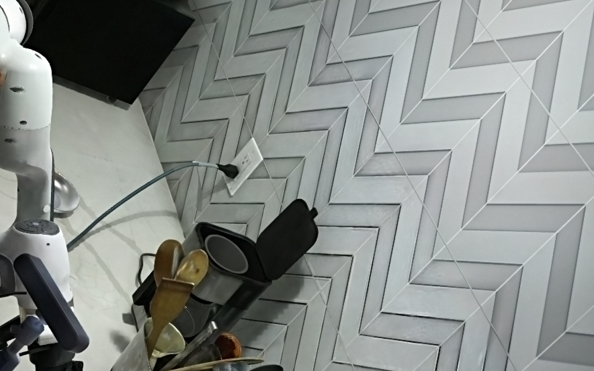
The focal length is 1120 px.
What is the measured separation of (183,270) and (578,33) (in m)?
0.829

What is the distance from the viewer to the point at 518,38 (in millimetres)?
2032

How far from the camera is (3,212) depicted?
228.2cm

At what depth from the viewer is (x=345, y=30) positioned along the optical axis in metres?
2.423

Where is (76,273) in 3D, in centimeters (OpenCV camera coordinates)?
(-45.2, 18.1, 229.0)

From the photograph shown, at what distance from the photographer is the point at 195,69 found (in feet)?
9.325

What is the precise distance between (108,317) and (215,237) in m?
0.269

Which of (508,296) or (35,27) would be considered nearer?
(508,296)

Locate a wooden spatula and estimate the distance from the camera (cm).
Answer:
(173, 290), 194.0 cm

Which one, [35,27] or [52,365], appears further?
[35,27]

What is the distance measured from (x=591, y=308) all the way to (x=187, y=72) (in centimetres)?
142.9

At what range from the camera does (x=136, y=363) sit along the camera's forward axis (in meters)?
1.994

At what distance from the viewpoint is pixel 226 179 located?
2.586 m

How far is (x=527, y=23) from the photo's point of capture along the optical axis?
2.025m

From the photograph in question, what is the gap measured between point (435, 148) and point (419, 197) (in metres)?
0.098

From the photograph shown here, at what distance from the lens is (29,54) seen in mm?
1705

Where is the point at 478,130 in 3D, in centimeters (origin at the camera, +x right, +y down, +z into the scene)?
(33.1, -10.0, 204.2)

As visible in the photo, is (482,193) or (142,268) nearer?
(482,193)
